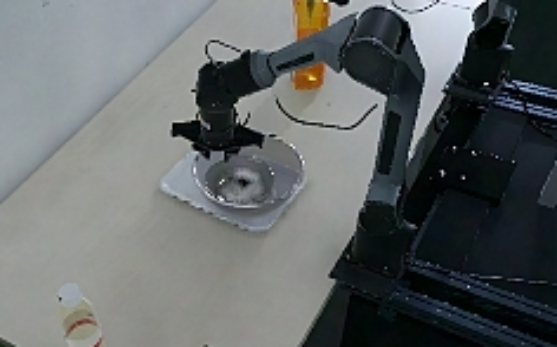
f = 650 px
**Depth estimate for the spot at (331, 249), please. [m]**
About 1.25m

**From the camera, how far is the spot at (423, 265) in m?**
About 1.15m

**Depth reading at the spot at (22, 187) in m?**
About 1.35m

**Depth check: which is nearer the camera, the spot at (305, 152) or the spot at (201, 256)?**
The spot at (201, 256)

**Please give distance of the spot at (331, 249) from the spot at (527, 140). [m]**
About 0.52m

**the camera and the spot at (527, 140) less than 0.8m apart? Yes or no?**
No

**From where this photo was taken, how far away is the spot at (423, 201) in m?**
About 1.38m

